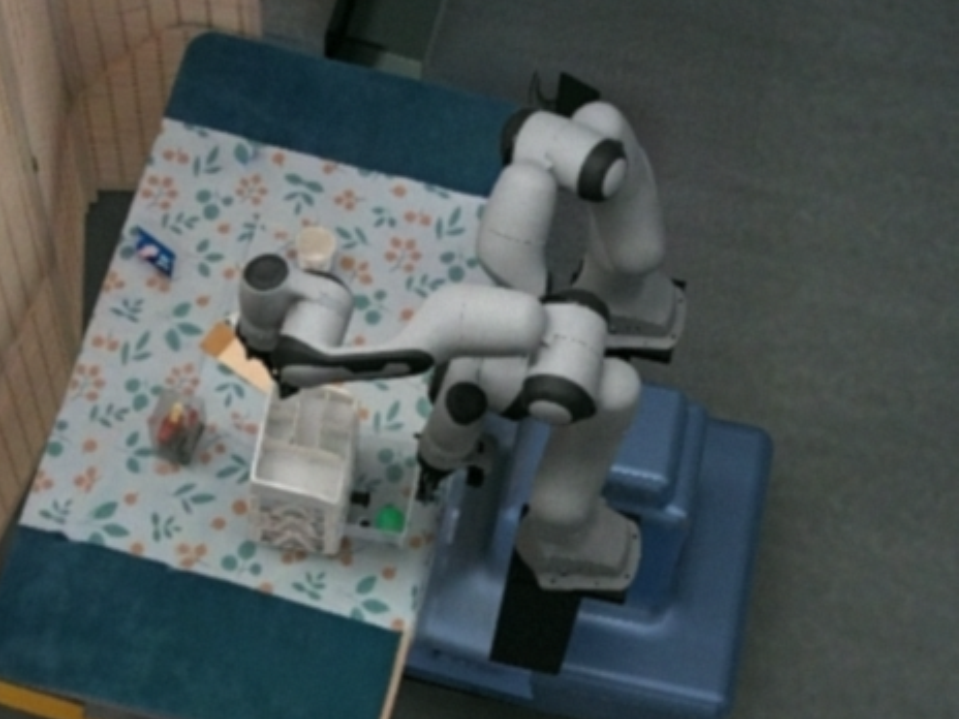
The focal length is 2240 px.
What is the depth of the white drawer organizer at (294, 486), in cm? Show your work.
Actual size: about 30.3 cm
Edges: (318, 551), (350, 390)
Size in the image = sqrt((350 - 318)^2 + (551 - 390)^2) = 164 px
Distance from the camera = focal length * actual size / size in the image = 2240 * 30.3 / 164 = 413.9 cm
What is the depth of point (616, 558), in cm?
391.5
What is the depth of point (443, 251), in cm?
425.9
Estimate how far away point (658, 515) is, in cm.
410.4
